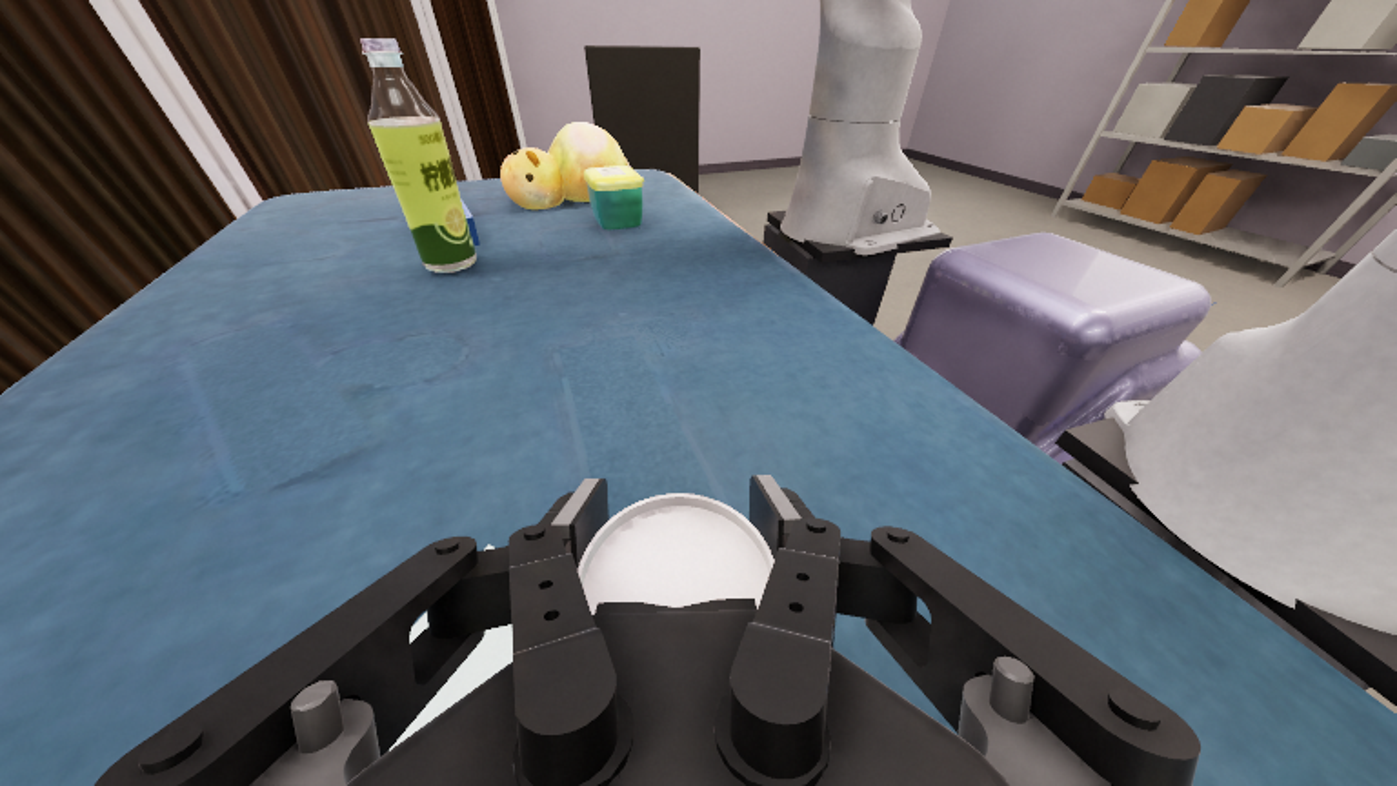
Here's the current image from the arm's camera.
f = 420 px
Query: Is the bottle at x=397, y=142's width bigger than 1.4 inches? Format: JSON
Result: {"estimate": true}
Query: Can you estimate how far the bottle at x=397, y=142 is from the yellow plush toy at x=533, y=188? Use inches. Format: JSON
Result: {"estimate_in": 10.5}
